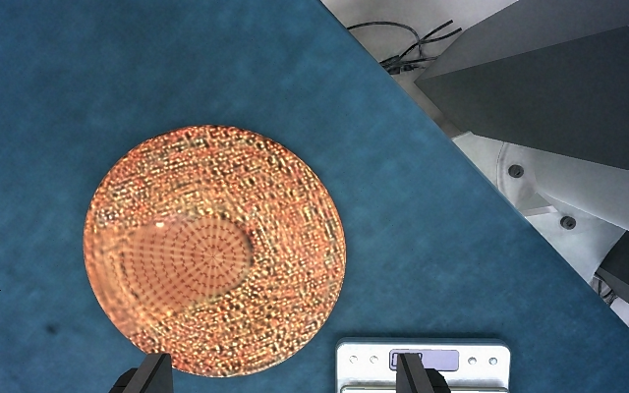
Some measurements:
estimated width of the round woven coaster = 15 cm.
distance from camera to the round woven coaster = 29 cm.
